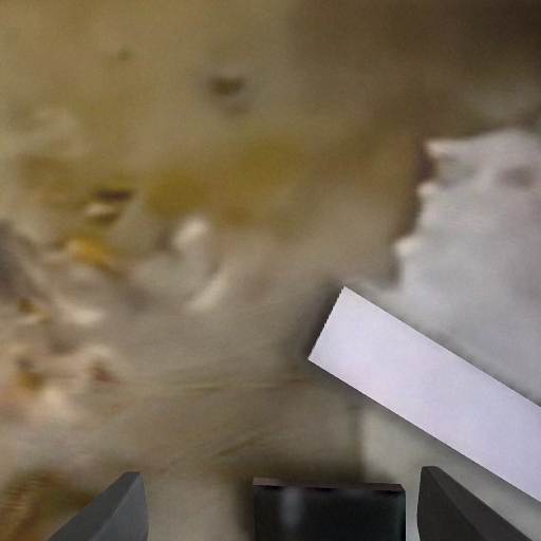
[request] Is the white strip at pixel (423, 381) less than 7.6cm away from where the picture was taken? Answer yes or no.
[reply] no
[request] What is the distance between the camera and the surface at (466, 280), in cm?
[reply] 12.3cm
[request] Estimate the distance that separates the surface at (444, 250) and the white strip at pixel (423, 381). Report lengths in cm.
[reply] 3.0cm
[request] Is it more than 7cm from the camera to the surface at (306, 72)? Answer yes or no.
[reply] yes
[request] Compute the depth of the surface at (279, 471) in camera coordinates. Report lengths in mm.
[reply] 121mm
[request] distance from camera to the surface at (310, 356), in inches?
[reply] 4.7in
